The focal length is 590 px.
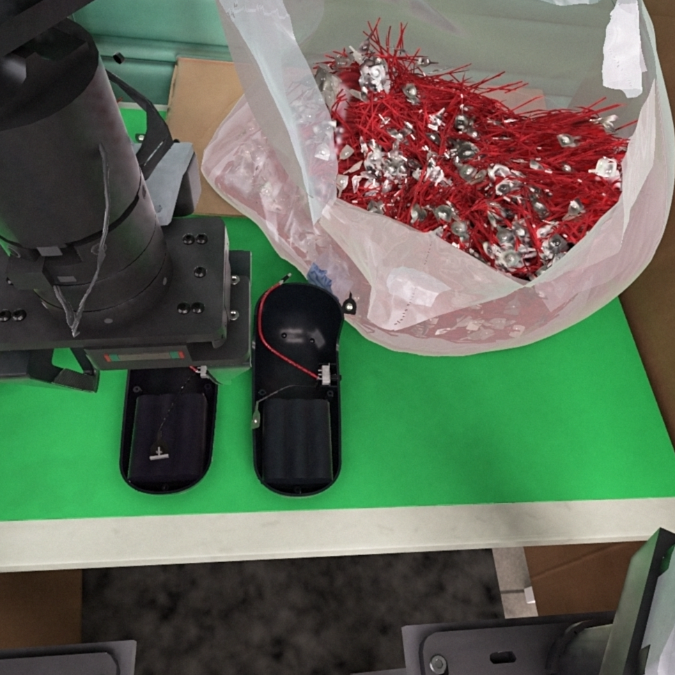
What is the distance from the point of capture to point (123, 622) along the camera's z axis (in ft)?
3.181

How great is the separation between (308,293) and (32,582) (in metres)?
0.558

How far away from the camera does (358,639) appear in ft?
3.299

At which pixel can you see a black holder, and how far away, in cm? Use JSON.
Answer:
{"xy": [290, 317], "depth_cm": 42.4}

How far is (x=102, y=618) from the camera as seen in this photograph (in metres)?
0.968

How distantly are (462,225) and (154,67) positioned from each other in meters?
0.354

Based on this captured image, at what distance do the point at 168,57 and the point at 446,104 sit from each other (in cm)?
27.1

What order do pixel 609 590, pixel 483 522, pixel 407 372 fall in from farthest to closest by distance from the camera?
pixel 609 590 → pixel 407 372 → pixel 483 522

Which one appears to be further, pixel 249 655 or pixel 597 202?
pixel 249 655

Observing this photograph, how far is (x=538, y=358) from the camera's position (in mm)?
457

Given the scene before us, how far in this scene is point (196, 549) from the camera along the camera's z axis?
355 mm

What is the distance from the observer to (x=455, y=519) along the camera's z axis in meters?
0.386

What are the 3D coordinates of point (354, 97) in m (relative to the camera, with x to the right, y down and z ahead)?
(0.014, -0.198, 0.490)

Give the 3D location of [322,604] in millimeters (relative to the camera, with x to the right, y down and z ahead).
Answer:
(-26, 464, 1025)

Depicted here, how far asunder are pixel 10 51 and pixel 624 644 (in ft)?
0.916

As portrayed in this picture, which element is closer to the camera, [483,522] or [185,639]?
[483,522]

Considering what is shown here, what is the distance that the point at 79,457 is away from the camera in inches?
14.60

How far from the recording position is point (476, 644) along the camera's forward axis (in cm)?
32.6
